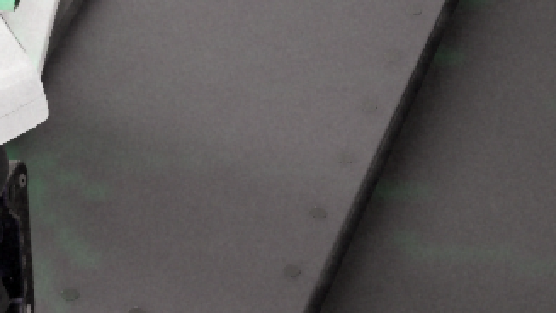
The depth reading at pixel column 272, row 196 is 1.25 m.
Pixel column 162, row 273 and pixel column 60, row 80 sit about 0.15 m from each other.
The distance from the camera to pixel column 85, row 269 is 1.19 m.
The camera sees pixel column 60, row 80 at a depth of 1.30 m.
